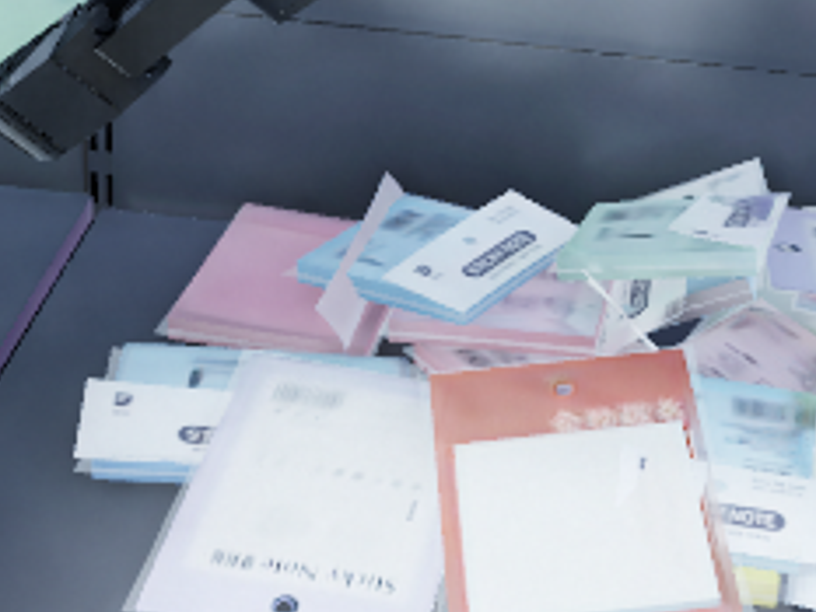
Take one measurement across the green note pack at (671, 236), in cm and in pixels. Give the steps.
Real size ≈ 7.9 cm
Edge pixels: (567, 242), (773, 232)
Size in pixels = √((773 − 567)² + (242 − 232)²) = 206 px
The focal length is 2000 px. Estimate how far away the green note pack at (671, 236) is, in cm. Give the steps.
Distance from the camera = focal length × real size ÷ size in pixels = 2000 × 7.9 ÷ 206 = 76.7 cm
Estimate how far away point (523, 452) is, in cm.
65.4
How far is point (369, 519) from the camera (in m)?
0.639
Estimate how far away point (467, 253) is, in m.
0.757
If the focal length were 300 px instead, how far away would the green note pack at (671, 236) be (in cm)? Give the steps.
Distance from the camera = focal length × real size ÷ size in pixels = 300 × 7.9 ÷ 206 = 11.5 cm
